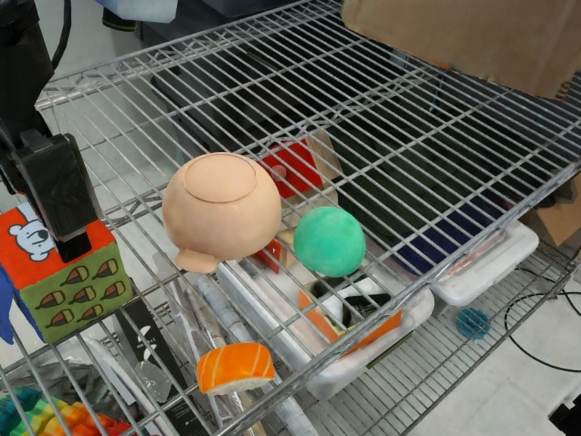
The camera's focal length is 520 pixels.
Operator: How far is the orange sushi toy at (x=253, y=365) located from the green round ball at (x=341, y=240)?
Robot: 130 mm
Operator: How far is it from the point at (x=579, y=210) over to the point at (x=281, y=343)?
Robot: 737 mm
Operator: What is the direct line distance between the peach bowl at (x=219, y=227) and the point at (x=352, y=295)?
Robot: 481 mm
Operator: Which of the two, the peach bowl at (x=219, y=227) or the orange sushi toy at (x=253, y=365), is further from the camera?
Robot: the peach bowl
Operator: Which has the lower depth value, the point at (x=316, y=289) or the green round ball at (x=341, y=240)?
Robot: the green round ball at (x=341, y=240)
